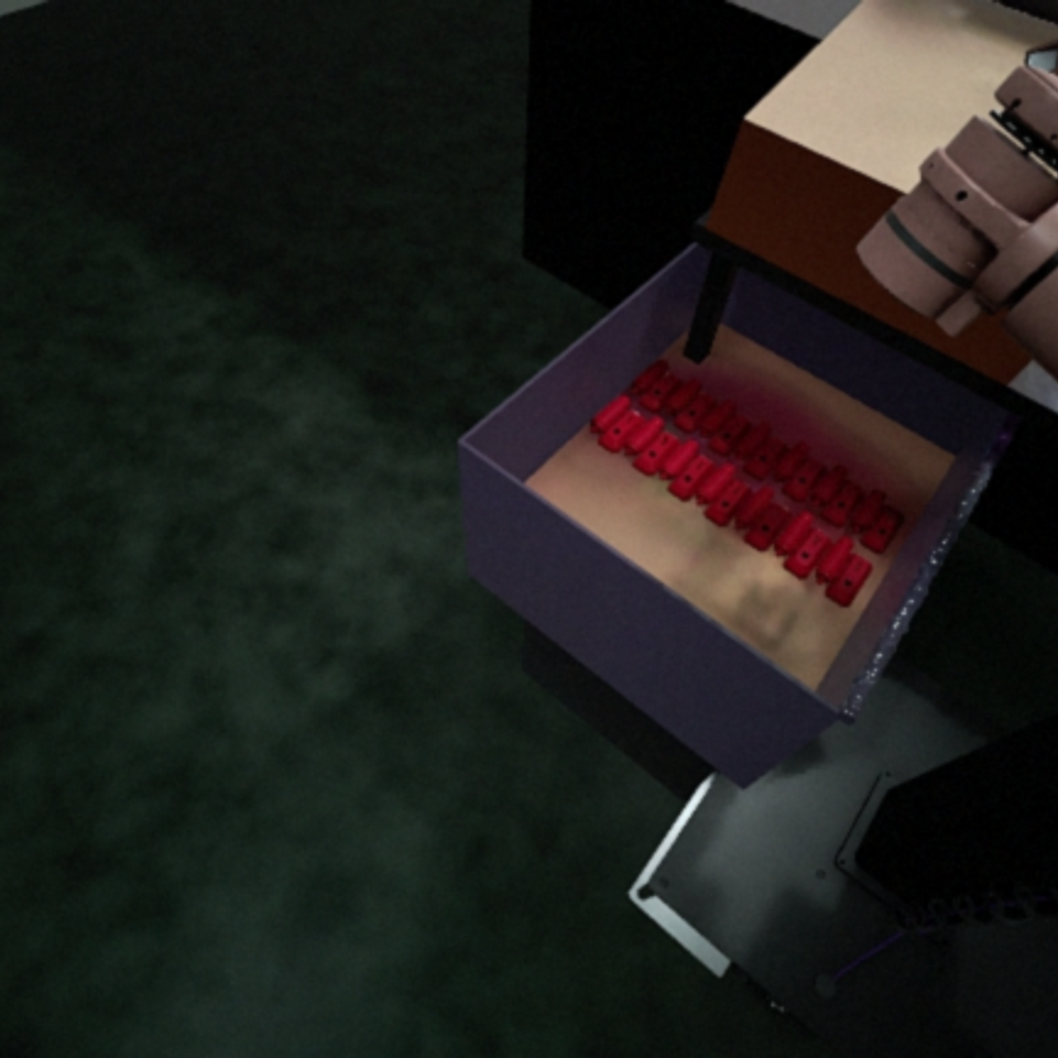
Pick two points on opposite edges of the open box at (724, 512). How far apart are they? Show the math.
True size: about 56.4 cm
Edges: (515, 391), (910, 620)
Apparent size = sqrt((910 - 515)^2 + (620 - 391)^2) = 457 px
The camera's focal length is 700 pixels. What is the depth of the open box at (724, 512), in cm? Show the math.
Depth = focal length * true size / apparent size = 700 * 56.4 / 457 = 86.4 cm
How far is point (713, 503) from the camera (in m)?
1.105
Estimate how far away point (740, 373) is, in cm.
128.1
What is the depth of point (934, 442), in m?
1.219
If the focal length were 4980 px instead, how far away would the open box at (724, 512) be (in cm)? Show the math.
Depth = focal length * true size / apparent size = 4980 * 56.4 / 457 = 614.6 cm
